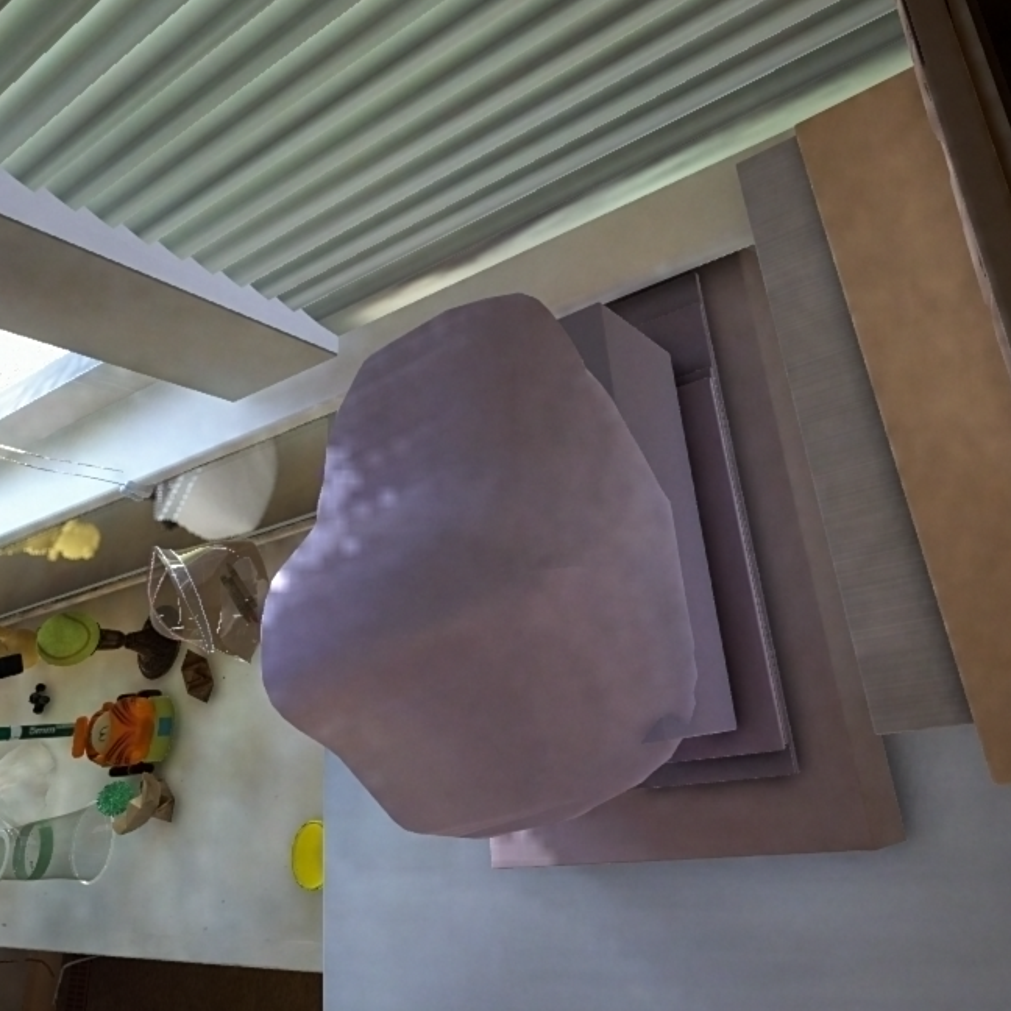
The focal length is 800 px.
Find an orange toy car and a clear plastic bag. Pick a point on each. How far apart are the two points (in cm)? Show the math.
Orange toy car: pixel (134, 738), depth ≈ 95.1 cm
Clear plastic bag: pixel (230, 576), depth ≈ 91.6 cm
Offset in the image plane ≈ 23.9 cm
Depth offset = 95.1 − 91.6 = 3.5 cm
Total distance = √(offset in the image plane² + depth offset²) = √(23.9² + 3.5²) = 24.2 cm
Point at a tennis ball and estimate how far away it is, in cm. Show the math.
Pixel: (77, 645)
Opposite edges: (67, 611), (67, 665)
Size in pixels = 665 − 611 = 54 px
Actual size ≈ 6.2 cm
Depth = focal length × actual size ÷ size in pixels = 800 × 6.2 ÷ 54 = 91.9 cm
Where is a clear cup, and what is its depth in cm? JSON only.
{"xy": [42, 855], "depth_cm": 93.7}
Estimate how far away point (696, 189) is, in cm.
41.7
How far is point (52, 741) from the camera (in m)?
1.130
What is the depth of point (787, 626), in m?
0.356
